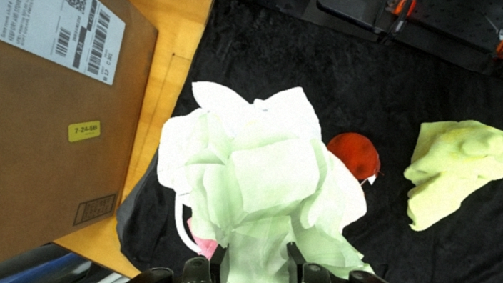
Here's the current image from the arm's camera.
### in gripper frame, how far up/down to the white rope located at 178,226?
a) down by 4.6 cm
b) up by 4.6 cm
a)

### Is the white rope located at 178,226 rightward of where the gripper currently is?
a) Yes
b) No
b)

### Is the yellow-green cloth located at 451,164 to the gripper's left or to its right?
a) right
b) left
a)

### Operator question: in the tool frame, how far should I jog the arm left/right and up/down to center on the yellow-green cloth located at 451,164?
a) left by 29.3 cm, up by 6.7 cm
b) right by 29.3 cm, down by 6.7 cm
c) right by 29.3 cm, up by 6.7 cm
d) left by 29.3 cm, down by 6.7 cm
c)

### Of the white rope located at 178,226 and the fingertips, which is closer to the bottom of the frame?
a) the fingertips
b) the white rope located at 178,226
a)

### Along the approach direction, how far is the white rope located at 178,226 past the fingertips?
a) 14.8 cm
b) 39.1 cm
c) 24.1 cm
c)

